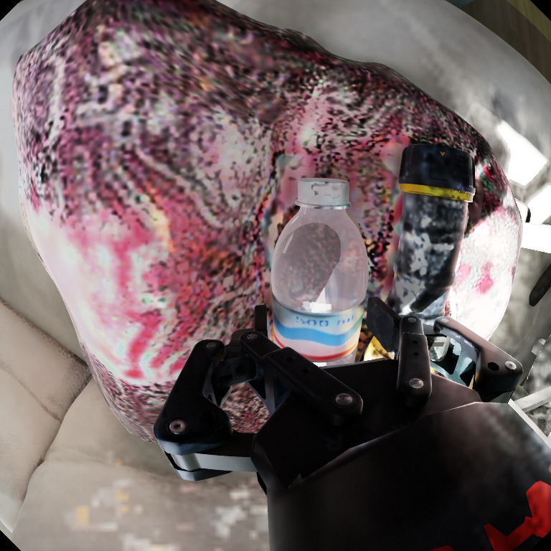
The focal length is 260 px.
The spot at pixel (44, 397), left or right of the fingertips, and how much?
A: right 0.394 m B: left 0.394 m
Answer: B
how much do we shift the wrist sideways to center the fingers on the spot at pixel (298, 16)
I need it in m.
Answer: Left 0.004 m.
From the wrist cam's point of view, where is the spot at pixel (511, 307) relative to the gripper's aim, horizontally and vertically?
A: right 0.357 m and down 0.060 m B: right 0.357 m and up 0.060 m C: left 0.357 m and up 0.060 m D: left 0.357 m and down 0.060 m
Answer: A
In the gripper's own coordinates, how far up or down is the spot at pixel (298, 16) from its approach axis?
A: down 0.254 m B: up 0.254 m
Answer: B
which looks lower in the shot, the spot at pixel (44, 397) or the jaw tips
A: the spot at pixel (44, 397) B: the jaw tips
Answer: A
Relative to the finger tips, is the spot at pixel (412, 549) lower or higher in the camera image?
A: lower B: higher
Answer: A
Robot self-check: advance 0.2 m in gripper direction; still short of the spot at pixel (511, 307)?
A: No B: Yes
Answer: A
